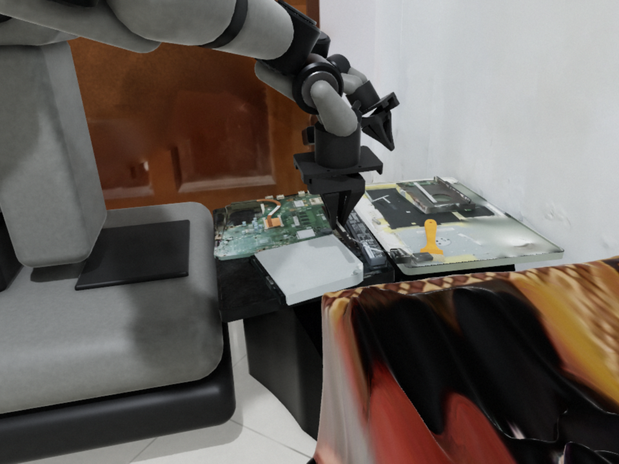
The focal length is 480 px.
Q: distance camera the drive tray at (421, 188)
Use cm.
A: 87.7 centimeters.
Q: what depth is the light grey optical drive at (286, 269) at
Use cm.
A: 62.2 centimeters.
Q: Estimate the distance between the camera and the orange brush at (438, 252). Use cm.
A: 66.0 centimeters.
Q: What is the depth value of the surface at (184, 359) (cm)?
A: 56.6 centimeters.
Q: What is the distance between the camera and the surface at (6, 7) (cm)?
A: 26.5 centimeters.
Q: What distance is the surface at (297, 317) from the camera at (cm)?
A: 59.6 centimeters.
